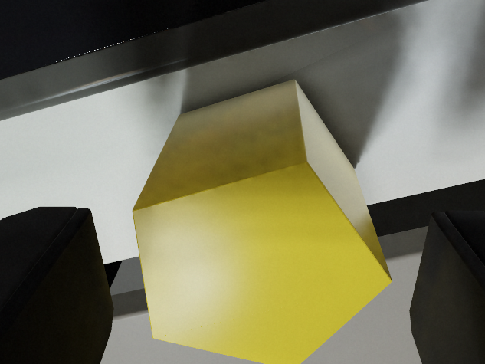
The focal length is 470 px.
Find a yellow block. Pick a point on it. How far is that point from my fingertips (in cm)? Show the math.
Where the fingertips would meet: pixel (262, 261), depth ≈ 7.9 cm
Yellow block: pixel (304, 262), depth ≈ 7.0 cm
Ahead = object depth - fingertip depth = 7.0 - 7.9 = -0.9 cm
Right of the fingertips ≈ 0.6 cm
Down from the fingertips ≈ -0.1 cm
Total distance = sqrt(ahead^2 + right^2 + down^2) = sqrt((-0.9)^2 + 0.6^2 + (-0.1)^2) = 1.1 cm
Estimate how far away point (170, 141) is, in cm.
8.5
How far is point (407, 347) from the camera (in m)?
0.299
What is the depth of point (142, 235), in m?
0.068
